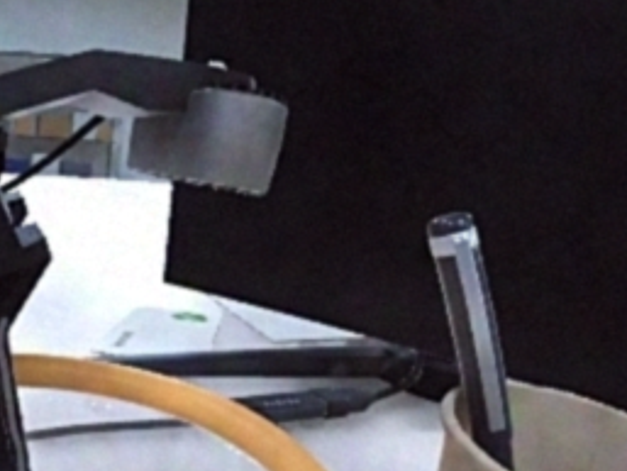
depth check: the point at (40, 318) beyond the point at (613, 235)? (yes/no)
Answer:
yes
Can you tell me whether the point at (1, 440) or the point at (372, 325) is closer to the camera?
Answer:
the point at (1, 440)
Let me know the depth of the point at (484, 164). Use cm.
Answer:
approx. 31.1 cm
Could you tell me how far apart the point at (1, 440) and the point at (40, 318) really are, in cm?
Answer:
approx. 30.3 cm
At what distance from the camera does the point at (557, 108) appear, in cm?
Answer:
approx. 29.5 cm
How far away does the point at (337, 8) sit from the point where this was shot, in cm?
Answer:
approx. 33.4 cm
